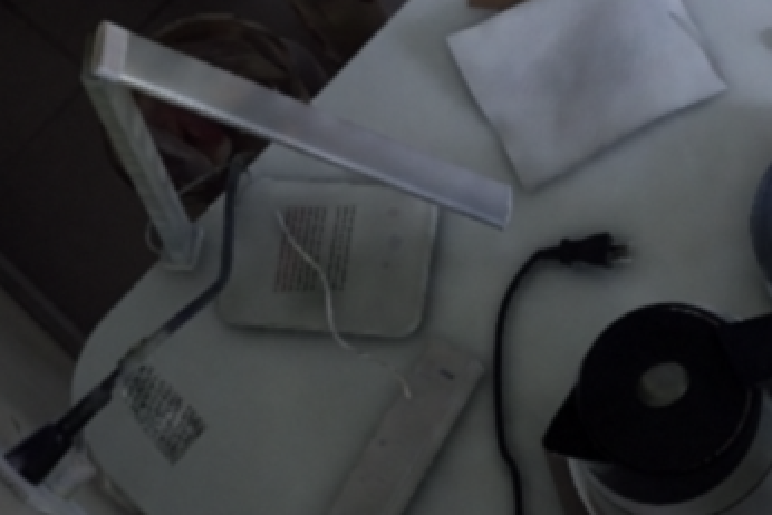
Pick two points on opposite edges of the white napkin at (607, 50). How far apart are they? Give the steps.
Physical span ≈ 17.1 cm
Endpoints: (486, 115), (684, 10)
Span in pixels = √((684 - 486)² + (115 - 10)²) = 224 px
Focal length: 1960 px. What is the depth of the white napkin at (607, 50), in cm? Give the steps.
Depth = focal length × physical span / span in pixels = 1960 × 17.1 / 224 = 149.6 cm
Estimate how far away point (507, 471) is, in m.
1.370
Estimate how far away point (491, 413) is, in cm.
139.1
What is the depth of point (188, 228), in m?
1.451
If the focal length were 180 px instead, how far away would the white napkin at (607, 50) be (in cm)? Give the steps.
Depth = focal length × physical span / span in pixels = 180 × 17.1 / 224 = 13.7 cm
